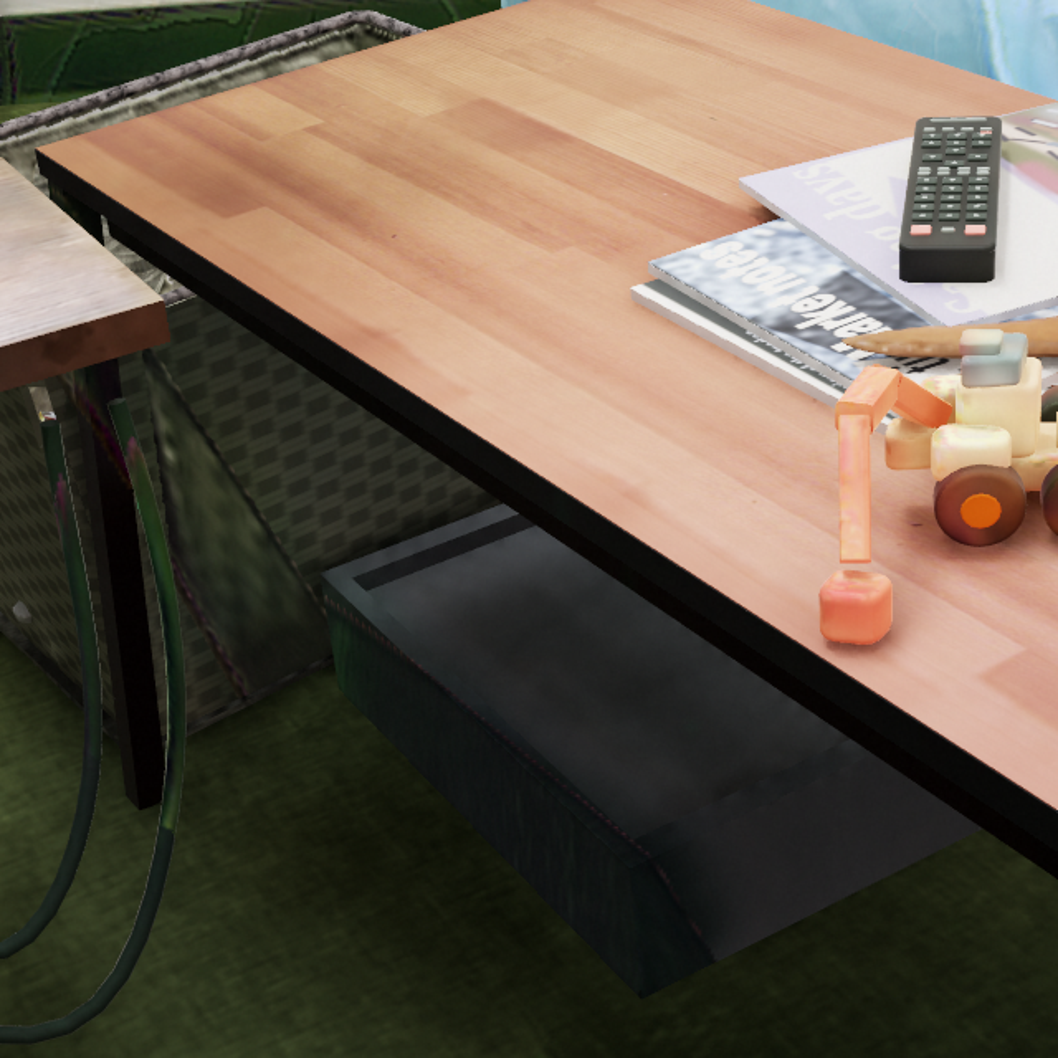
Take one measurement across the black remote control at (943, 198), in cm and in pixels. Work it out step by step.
Physical size ~ 4.3 cm
Edge pixels: (904, 196), (998, 201)
Size in pixels = sqrt((998 - 904)**2 + (201 - 196)**2) = 94 px
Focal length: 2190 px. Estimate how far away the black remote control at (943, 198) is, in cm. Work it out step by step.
Depth = focal length * physical size / size in pixels = 2190 * 4.3 / 94 = 100.2 cm
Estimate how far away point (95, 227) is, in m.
1.30
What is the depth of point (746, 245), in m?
1.05
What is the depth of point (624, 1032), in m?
1.27
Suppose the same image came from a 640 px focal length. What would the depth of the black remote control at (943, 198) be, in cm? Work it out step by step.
Depth = focal length * physical size / size in pixels = 640 * 4.3 / 94 = 29.3 cm
